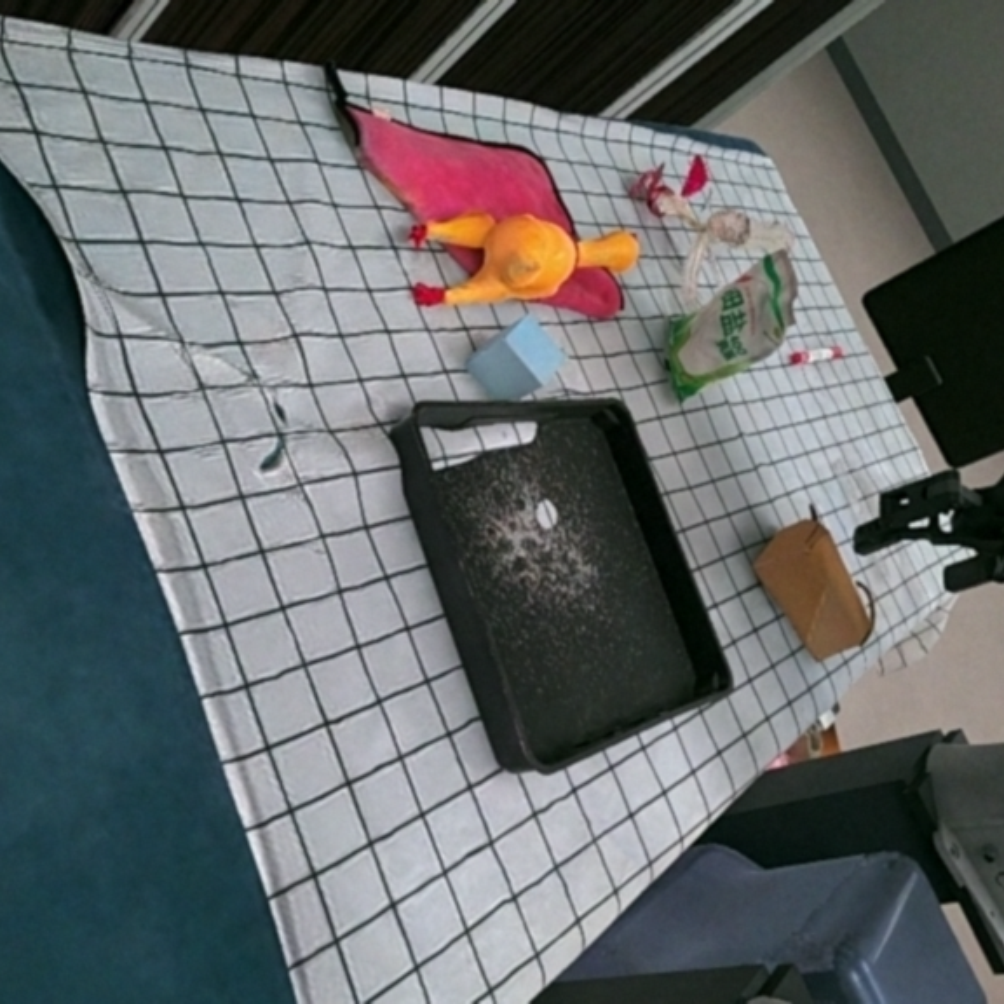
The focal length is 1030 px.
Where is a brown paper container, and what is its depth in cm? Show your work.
Location: (802, 548)
Edges: (779, 531), (856, 646)
Size in the image = √((856 − 779)² + (646 − 531)²) = 138 px
Actual size ≈ 14.2 cm
Distance = focal length × actual size ÷ size in the image = 1030 × 14.2 ÷ 138 = 106.0 cm
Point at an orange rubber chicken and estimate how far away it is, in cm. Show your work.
Location: (541, 253)
Edges: (521, 216), (526, 299)
Size in the image = √((526 − 521)² + (299 − 216)²) = 83 px
Actual size ≈ 7.4 cm
Distance = focal length × actual size ÷ size in the image = 1030 × 7.4 ÷ 83 = 91.8 cm
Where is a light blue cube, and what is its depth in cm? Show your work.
Location: (504, 368)
Edges: (484, 388), (548, 334)
Size in the image = √((548 − 484)² + (388 − 334)²) = 84 px
Actual size ≈ 7.1 cm
Distance = focal length × actual size ÷ size in the image = 1030 × 7.1 ÷ 84 = 87.1 cm
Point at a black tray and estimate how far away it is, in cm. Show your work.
Location: (555, 685)
Edges: (491, 401), (623, 740)
Size in the image = √((623 − 491)² + (740 − 401)²) = 364 px
Actual size ≈ 28.3 cm
Distance = focal length × actual size ÷ size in the image = 1030 × 28.3 ÷ 364 = 80.1 cm
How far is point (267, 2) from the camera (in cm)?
116.3
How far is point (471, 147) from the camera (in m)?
0.96
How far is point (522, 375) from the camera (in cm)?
84.3
